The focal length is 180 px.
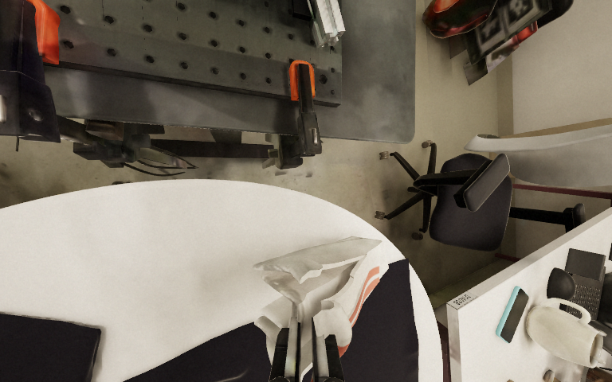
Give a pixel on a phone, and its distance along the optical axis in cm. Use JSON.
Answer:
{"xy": [511, 313], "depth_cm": 46.7}

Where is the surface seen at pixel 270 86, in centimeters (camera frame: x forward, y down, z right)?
(19.2, -11.2, -3.8)

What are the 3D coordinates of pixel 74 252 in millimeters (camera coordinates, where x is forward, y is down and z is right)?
(179, 62, -231)

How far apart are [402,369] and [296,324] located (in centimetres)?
39.8

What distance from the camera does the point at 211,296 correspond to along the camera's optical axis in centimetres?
22.5

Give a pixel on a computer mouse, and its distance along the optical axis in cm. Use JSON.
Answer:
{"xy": [561, 280], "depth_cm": 53.5}

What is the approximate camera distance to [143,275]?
0.20 m

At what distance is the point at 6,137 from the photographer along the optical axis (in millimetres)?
647

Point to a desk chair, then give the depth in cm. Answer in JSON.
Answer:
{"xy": [464, 209], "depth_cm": 78.6}

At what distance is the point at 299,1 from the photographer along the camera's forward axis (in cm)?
19.0

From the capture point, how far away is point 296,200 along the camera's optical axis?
0.26m

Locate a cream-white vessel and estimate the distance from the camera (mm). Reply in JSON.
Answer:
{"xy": [539, 323], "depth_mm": 483}

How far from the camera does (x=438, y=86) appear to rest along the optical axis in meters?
1.39

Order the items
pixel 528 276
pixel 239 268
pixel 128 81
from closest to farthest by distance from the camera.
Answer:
pixel 128 81 < pixel 239 268 < pixel 528 276

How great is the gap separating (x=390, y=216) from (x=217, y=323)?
1.15m

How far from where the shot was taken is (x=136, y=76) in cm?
15.8

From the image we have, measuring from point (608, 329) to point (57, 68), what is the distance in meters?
1.49

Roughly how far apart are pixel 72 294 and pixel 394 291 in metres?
0.43

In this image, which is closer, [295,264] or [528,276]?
[295,264]

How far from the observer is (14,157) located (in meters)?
0.66

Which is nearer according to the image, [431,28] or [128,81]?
[128,81]
